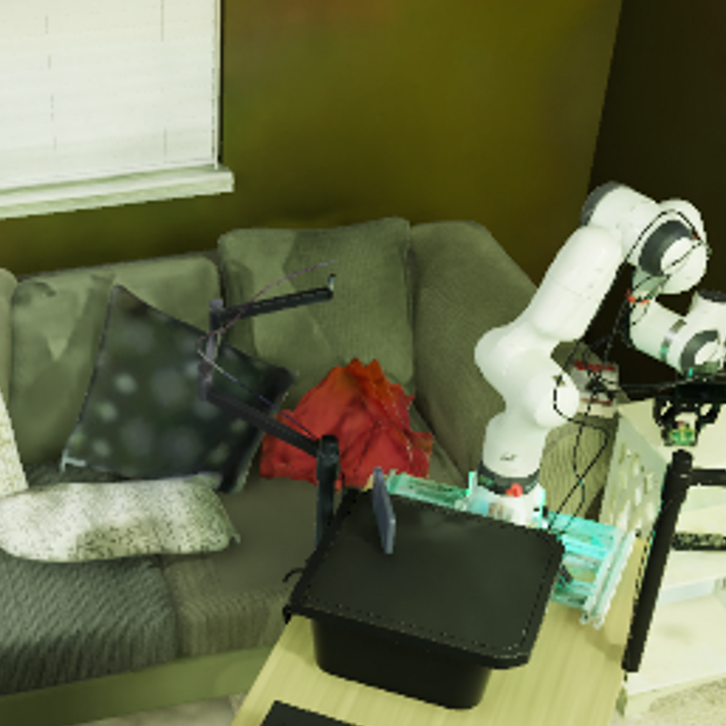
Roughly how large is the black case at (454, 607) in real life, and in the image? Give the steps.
Real span: about 41.5 cm
Endpoints: (305, 565), (538, 632)
Span in the image = sqrt((538 - 305)^2 + (632 - 565)^2) = 242 px
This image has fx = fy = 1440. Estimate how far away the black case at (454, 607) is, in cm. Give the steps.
Depth = focal length * real span / span in the image = 1440 * 41.5 / 242 = 246.9 cm
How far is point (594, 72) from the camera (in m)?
4.049
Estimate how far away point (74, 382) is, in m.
3.567
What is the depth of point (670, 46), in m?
3.746
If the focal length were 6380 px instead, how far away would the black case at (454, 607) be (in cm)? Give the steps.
Depth = focal length * real span / span in the image = 6380 * 41.5 / 242 = 1094.1 cm
